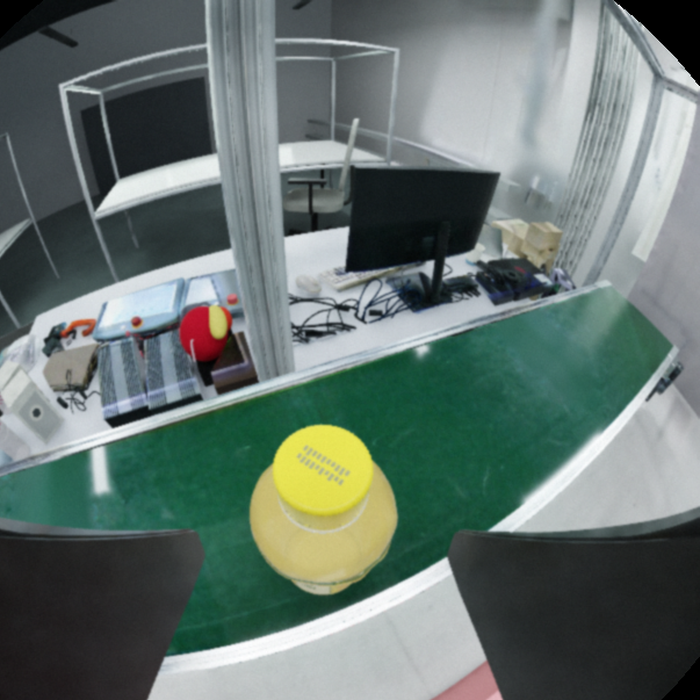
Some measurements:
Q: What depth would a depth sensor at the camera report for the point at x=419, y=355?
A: ~43.3cm
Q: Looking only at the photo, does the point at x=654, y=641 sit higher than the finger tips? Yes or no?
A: no
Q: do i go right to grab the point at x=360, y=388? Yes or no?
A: yes
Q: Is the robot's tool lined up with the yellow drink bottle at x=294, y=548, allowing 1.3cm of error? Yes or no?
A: no
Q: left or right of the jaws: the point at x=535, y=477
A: right
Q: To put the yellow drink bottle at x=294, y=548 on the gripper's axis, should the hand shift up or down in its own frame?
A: down
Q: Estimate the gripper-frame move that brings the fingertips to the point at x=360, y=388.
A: 4.0cm right, then 7.1cm down, then 30.6cm forward
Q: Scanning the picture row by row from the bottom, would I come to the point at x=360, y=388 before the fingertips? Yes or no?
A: no
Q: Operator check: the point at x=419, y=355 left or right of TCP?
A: right
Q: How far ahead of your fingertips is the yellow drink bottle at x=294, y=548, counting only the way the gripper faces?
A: ~1.9cm
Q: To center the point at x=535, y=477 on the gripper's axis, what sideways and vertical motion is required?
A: 24.3cm right, then 14.2cm down
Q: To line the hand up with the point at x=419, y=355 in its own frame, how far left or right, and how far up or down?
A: 12.7cm right, then 4.4cm down
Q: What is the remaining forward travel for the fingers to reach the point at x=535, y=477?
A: ~19.2cm
